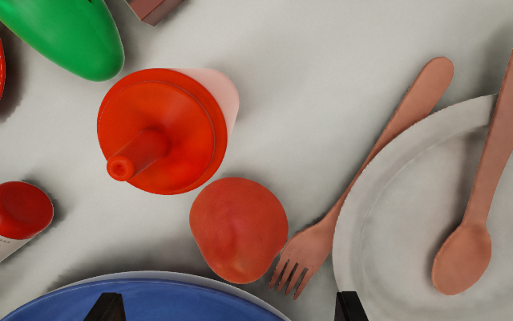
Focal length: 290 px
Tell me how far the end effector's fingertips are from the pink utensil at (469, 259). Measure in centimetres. 16.8 centimetres.
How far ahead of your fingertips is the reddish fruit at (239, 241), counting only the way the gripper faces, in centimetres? 2.2 centimetres.
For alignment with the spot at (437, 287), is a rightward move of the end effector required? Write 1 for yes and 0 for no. 1
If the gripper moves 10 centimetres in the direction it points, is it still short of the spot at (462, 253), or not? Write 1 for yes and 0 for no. 0
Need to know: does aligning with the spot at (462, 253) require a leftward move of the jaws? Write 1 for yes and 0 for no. 0
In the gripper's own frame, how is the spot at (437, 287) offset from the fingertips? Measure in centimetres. 13.1 centimetres right; 5.0 centimetres down; 6.6 centimetres forward.
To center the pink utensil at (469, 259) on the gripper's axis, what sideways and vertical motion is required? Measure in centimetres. 15.0 centimetres right; 3.0 centimetres down.
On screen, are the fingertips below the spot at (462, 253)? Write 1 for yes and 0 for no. 1.
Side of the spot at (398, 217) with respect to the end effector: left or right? Right.
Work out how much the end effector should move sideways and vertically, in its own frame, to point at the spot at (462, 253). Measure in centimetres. 14.6 centimetres right; 2.6 centimetres down.
